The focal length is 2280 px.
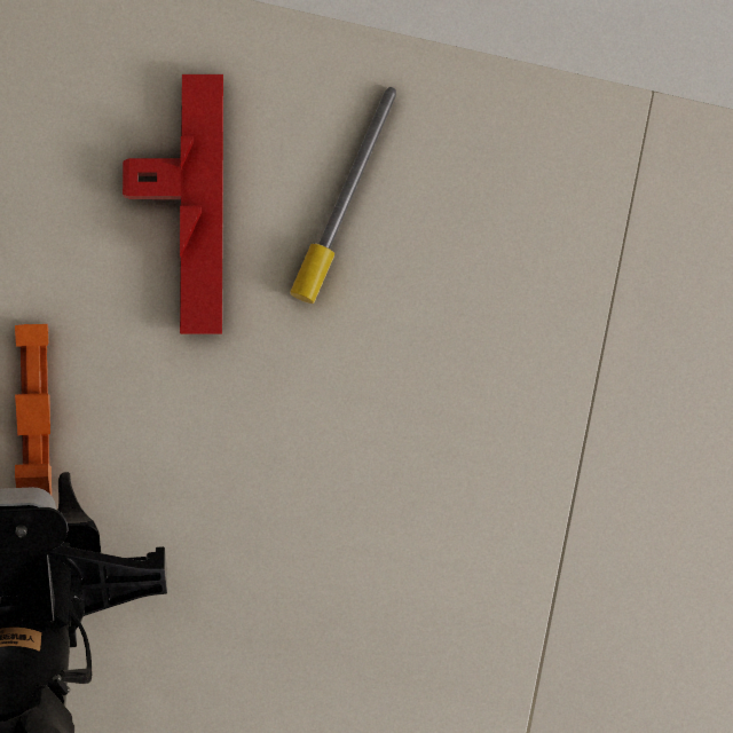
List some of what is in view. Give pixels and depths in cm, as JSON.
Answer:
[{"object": "orange bar", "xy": [36, 337], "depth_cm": 140.2}, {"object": "axle", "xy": [321, 257], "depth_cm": 141.2}, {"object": "divider", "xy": [191, 173], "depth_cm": 141.8}]

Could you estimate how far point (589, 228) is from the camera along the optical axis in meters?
1.44

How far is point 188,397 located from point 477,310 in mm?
188

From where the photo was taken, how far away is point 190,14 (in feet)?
4.76

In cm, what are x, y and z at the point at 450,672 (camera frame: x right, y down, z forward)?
(5.2, 18.7, 139.3)

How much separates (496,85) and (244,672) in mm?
403

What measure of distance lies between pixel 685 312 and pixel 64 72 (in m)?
0.42

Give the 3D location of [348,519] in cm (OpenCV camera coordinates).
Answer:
(-1.1, 9.4, 140.5)

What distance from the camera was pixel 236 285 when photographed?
4.674 feet

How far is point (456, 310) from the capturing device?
142.7 cm

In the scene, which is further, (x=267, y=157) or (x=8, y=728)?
(x=267, y=157)

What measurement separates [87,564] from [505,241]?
341 millimetres

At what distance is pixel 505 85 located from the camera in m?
1.45

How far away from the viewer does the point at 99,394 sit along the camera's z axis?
1.41m

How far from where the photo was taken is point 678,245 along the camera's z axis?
1439mm

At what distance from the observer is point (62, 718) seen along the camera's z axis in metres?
1.21

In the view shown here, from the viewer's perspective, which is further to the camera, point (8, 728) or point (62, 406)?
point (62, 406)
